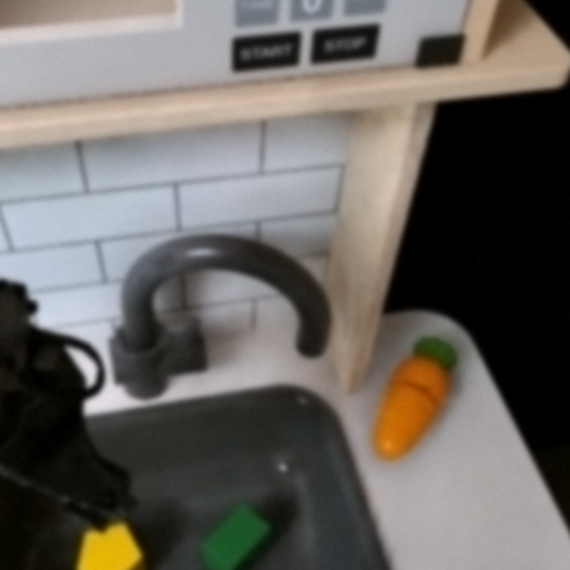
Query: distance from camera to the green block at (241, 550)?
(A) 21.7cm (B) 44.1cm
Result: (B)
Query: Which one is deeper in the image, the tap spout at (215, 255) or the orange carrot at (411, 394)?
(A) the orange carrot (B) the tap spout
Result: (A)
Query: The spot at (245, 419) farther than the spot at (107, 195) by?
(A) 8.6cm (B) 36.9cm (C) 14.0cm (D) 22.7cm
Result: (A)
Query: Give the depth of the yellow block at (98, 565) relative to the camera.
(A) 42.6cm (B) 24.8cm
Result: (A)
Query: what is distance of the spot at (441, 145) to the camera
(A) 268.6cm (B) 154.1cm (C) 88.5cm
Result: (B)
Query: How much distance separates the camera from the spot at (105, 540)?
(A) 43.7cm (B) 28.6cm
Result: (A)
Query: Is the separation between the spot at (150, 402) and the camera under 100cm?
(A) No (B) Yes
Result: (B)
